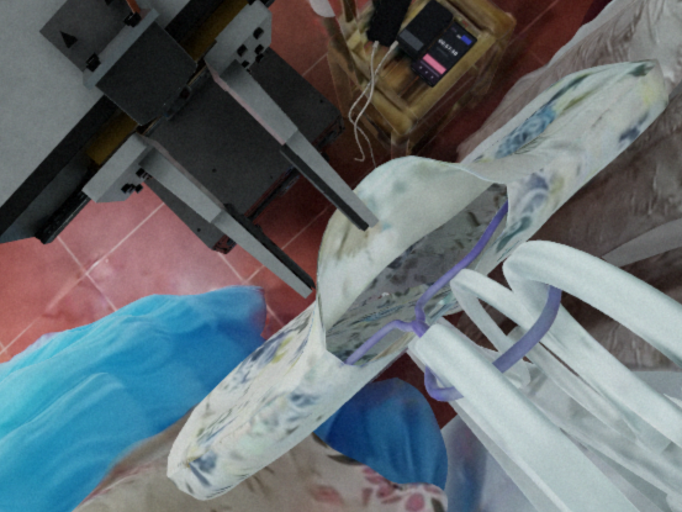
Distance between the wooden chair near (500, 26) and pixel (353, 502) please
114.4cm.
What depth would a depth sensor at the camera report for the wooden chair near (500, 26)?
127.1cm.
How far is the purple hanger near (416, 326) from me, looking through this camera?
22.2cm.
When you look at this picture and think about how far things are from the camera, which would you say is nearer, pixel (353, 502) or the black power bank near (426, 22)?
Pixel (353, 502).
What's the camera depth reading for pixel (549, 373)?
25.0cm.
